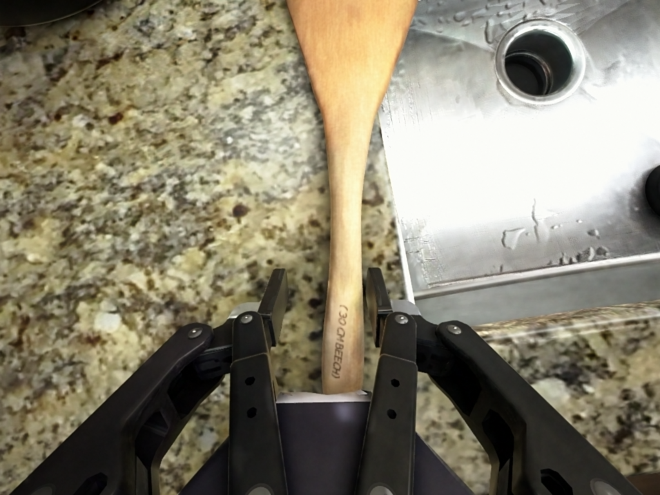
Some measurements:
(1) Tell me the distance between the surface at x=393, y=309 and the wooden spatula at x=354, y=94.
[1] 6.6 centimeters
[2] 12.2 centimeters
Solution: [2] 12.2 centimeters
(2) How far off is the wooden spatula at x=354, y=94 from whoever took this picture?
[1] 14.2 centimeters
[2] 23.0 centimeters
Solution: [1] 14.2 centimeters
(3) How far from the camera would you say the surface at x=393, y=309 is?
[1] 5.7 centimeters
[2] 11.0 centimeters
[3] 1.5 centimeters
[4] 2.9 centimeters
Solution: [2] 11.0 centimeters
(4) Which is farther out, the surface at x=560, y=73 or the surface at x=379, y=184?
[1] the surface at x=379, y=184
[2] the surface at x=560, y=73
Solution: [2] the surface at x=560, y=73
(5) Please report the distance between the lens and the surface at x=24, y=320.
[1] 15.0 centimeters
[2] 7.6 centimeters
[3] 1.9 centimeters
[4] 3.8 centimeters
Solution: [1] 15.0 centimeters
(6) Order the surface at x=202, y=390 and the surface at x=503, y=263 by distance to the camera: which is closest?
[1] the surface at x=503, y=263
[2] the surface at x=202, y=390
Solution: [2] the surface at x=202, y=390
